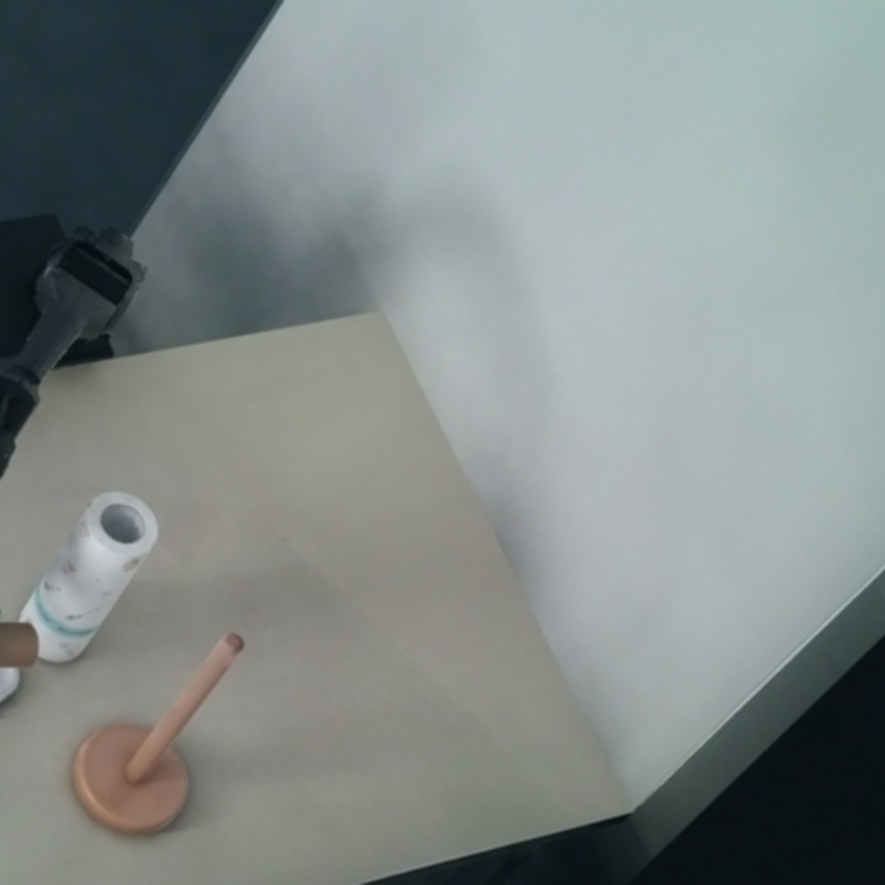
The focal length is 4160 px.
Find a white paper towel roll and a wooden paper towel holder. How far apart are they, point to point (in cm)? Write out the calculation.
White paper towel roll: pixel (103, 538), depth ≈ 443.9 cm
Wooden paper towel holder: pixel (141, 776), depth ≈ 455.0 cm
Gap across the image ≈ 26.6 cm
Depth gap = 455.0 − 443.9 = 11.1 cm
Distance = √(gap across the image² + depth gap²) = √(26.6² + 11.1²) = 28.8 cm
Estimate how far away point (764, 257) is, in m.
4.447
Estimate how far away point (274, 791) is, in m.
4.654
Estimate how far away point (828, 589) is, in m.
4.452
